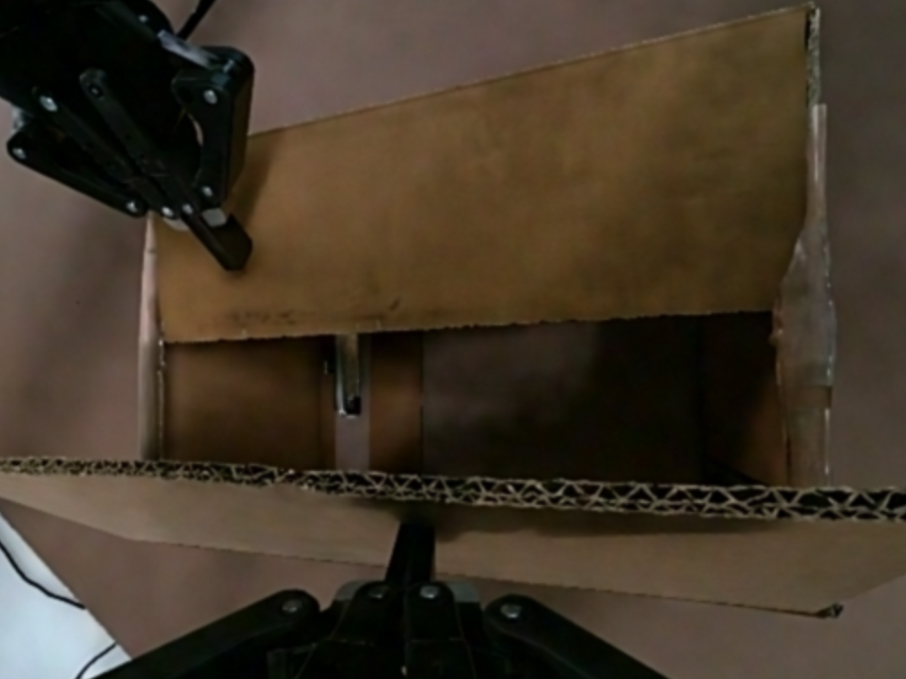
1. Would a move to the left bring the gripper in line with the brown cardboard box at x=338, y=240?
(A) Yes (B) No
A
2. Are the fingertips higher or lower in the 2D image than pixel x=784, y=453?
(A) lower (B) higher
A
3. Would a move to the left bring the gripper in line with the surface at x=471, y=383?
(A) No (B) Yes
A
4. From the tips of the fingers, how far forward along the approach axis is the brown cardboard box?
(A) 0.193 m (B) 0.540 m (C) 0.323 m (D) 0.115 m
D
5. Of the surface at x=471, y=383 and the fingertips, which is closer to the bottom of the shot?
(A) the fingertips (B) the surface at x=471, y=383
A
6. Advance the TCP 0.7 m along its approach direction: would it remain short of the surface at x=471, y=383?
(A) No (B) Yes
A
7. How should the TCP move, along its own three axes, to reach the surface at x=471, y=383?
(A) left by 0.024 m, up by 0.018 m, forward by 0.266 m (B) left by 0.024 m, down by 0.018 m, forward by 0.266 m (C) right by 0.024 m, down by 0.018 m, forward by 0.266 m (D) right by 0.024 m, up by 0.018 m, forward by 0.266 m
D
